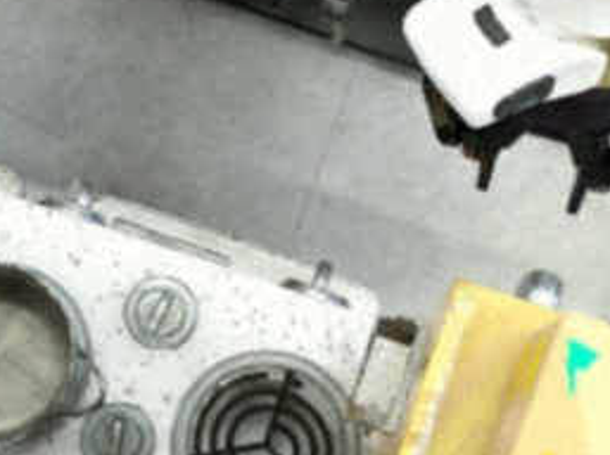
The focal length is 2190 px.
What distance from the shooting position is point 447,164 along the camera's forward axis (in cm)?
215.2

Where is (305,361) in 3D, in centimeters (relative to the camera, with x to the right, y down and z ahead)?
(0.0, 9.5, 155.4)

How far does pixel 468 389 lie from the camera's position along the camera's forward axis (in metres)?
1.121

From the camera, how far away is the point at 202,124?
2158mm

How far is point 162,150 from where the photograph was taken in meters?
2.156

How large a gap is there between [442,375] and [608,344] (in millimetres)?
128

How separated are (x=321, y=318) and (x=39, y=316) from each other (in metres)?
0.201

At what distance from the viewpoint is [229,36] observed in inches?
85.34

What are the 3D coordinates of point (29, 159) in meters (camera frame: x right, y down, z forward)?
(-0.271, -0.067, 2.156)

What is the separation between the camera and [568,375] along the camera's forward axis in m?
0.994

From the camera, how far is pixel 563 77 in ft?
3.297

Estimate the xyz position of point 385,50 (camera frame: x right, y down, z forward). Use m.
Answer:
(0.078, -0.172, 2.129)

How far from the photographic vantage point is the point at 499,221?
2.145m

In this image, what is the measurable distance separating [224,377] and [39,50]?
705mm

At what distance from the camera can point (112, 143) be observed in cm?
215.7
